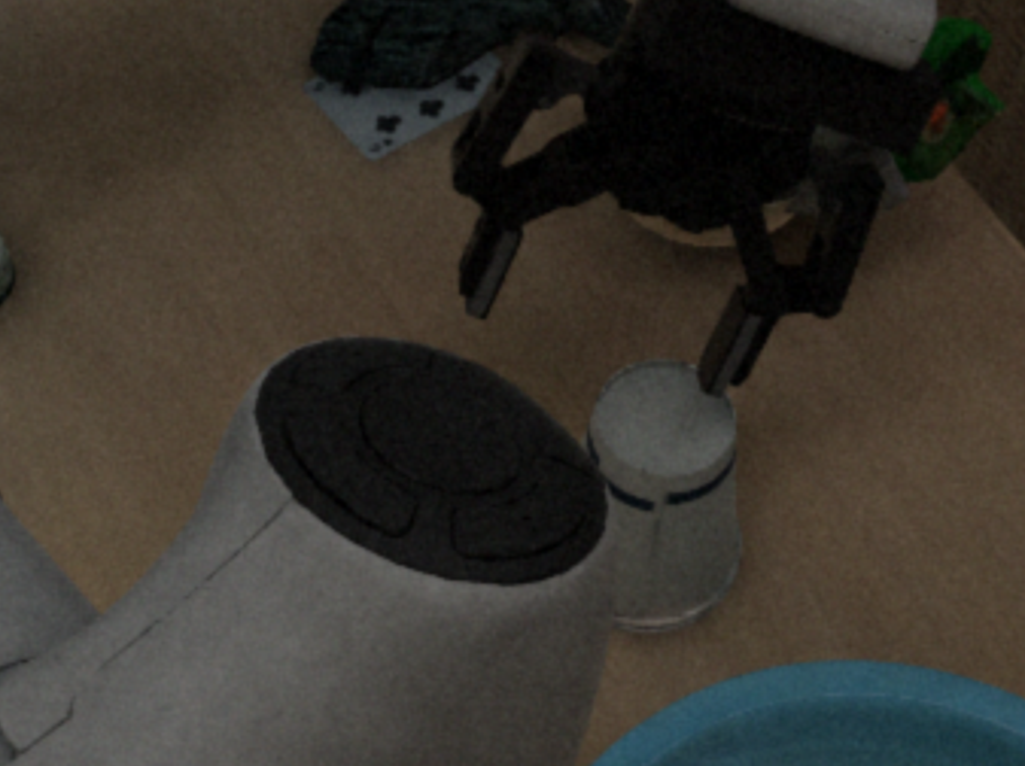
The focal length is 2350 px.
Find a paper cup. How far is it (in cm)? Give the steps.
Location: (652, 399)
Edge pixels: (655, 359), (668, 626)
Apparent span = sqrt((668 - 655)^2 + (626 - 359)^2) = 267 px
Physical span: about 11.0 cm
Depth = focal length * physical span / apparent span = 2350 * 11.0 / 267 = 96.8 cm
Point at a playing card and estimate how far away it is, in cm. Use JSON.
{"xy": [375, 132], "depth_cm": 108.4}
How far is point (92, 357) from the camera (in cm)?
99.2
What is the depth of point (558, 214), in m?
1.065
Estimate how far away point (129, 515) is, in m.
0.945
